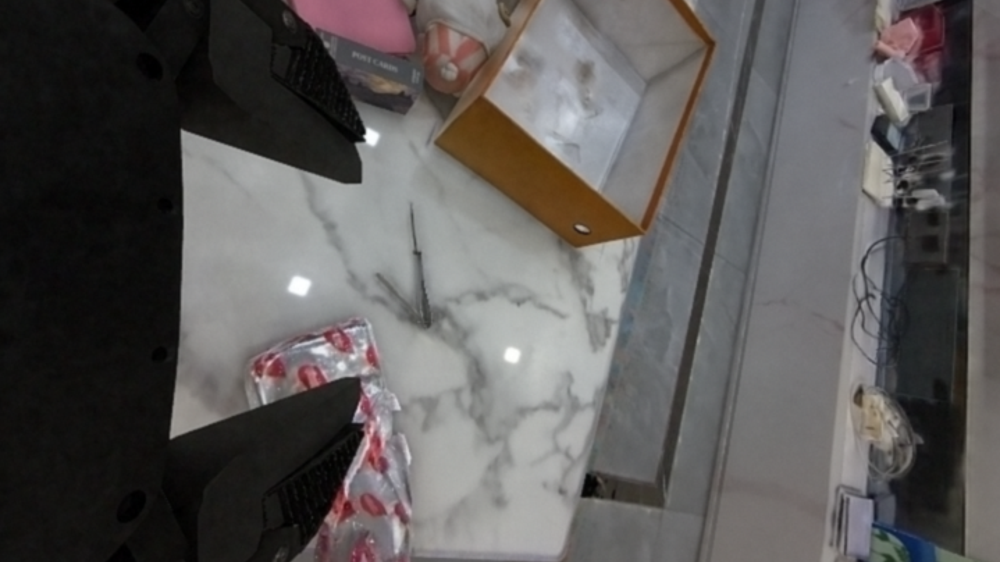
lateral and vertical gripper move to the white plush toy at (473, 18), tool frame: right by 0.2 cm / up by 24.8 cm
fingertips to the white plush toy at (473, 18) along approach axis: 18.2 cm
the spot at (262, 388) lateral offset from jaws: left by 13.3 cm
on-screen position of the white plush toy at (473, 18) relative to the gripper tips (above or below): above
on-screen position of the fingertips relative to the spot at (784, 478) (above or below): above
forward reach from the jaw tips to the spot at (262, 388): 9.5 cm
